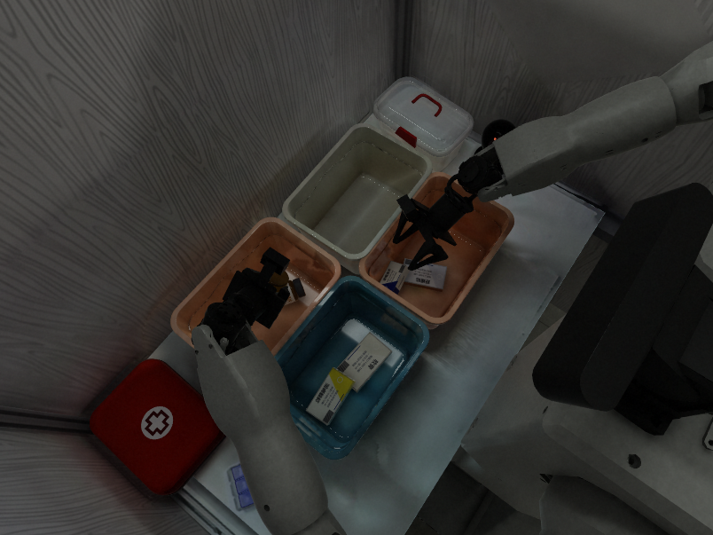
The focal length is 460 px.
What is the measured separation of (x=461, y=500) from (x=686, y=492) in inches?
47.18

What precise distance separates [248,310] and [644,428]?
1.933 feet

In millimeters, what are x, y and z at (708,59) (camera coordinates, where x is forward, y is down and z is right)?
(677, -316, 535)

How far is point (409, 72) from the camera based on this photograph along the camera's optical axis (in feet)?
4.344

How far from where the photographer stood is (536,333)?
1.810 m

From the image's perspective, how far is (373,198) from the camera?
123.4 centimetres

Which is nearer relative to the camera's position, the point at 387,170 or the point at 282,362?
the point at 282,362

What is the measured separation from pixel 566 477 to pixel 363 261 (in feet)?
2.080

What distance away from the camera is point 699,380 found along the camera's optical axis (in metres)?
0.271

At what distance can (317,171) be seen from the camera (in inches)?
42.39

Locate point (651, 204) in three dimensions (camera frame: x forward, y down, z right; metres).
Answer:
(0.316, -0.045, 0.209)

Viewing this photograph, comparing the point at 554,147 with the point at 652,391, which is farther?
the point at 554,147

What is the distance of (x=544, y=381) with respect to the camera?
281 mm

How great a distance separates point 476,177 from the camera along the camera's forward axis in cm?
82.5

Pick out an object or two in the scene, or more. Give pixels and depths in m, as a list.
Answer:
- grey bin (332, 204): 1.220 m
- white thin medicine box (372, 355): 1.052 m

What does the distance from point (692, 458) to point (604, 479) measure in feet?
0.204

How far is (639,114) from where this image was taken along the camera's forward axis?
2.343ft

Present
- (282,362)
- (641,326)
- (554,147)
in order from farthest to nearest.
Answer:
(282,362)
(554,147)
(641,326)
